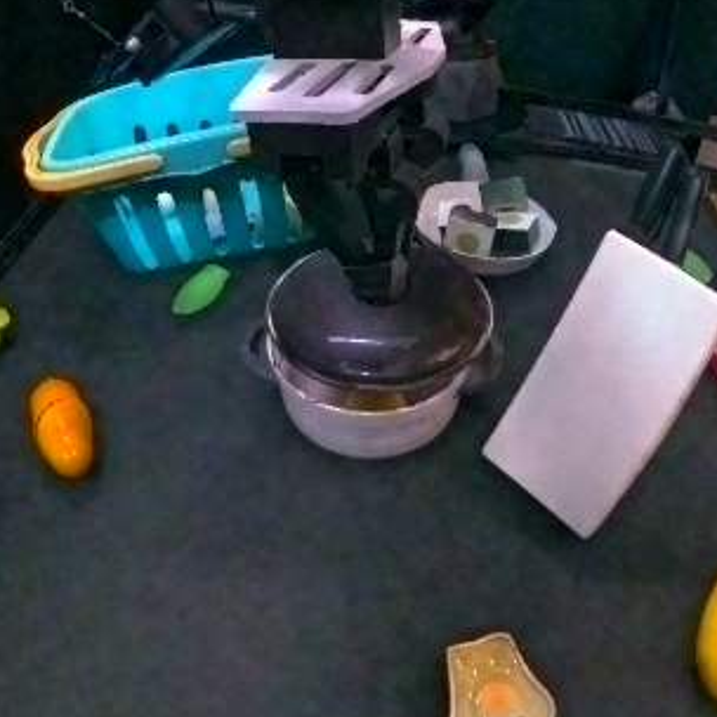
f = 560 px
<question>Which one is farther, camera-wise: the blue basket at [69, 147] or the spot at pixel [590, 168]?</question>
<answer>spot at pixel [590, 168]</answer>
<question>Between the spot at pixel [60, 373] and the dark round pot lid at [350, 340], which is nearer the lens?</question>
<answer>dark round pot lid at [350, 340]</answer>
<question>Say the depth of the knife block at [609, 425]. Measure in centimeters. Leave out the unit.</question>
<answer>25.0</answer>
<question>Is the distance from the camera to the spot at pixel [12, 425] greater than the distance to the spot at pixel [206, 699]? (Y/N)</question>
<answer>Y</answer>
